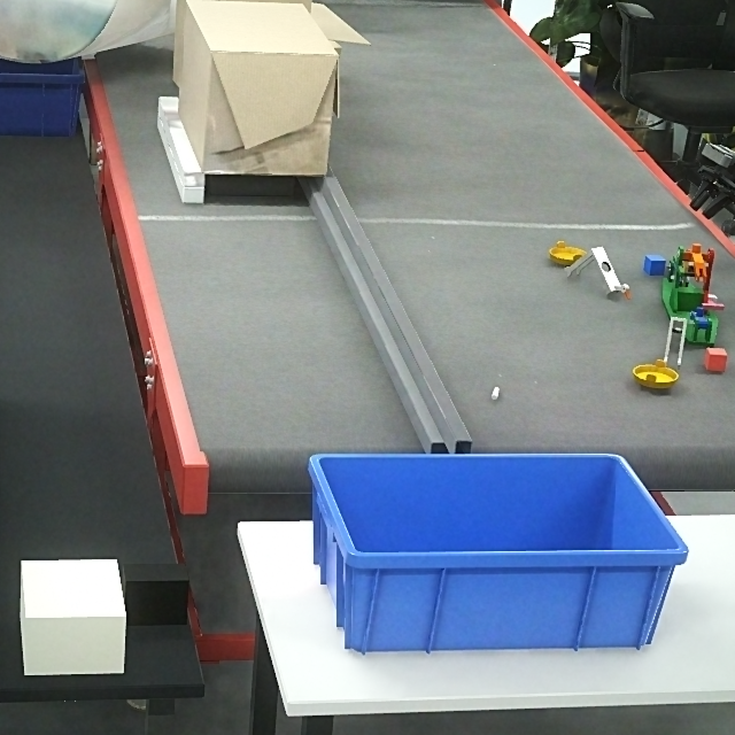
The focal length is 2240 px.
Input: please estimate depth for the pan located at <656, 380>
a: 26.6 ft
b: 7.6 ft
c: 14.2 ft
Output: c
Input: Identify the one closer to the camera: pixel <426, 208> or pixel <304, 373>.
a: pixel <426, 208>
b: pixel <304, 373>
Output: b
Input: Guess how far the white toy located at <600, 254> is from the lens.
a: 8.1 ft
b: 15.8 ft
c: 5.7 ft
d: 11.3 ft
Output: b
Input: please estimate depth for the carton located at <245, 55>
a: 16.4 ft
b: 8.2 ft
Output: a
Input: Along the viewing direction, how far away is pixel <637, 558>?
a: 5.5 ft
b: 11.1 ft
Output: b
